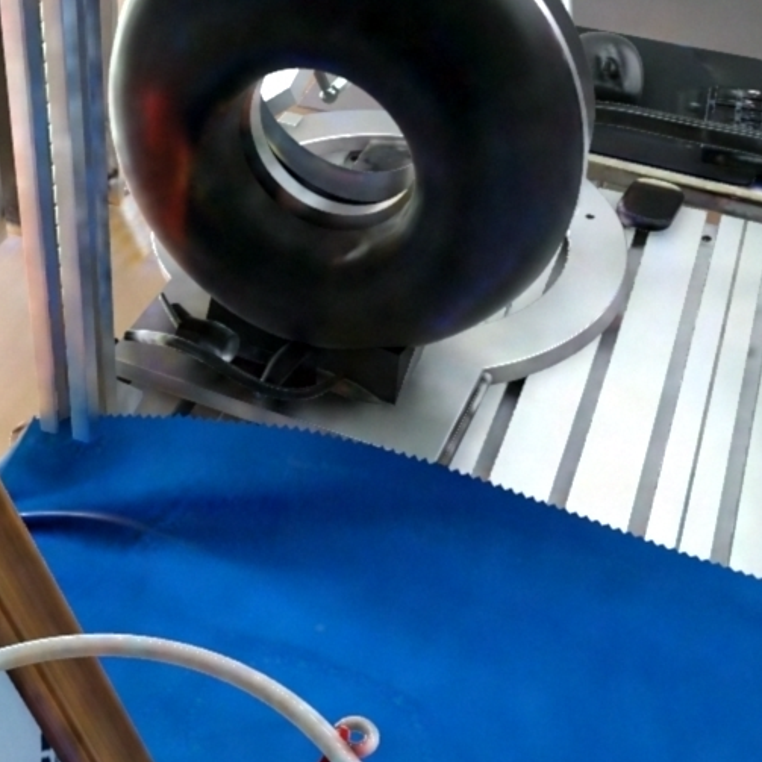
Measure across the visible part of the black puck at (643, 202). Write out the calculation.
Real span ≈ 3.7 cm
Endpoints: (621, 195), (676, 214)
Span in pixels = √((676 - 621)² + (214 - 195)²) = 58 px
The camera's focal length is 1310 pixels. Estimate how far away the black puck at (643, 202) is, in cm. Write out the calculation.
Depth = focal length · real span / span in pixels = 1310 · 3.7 / 58 = 83.6 cm
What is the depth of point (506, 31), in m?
0.570
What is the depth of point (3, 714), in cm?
39.3
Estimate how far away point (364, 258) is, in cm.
66.0
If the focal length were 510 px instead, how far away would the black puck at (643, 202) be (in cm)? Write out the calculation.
Depth = focal length · real span / span in pixels = 510 · 3.7 / 58 = 32.5 cm
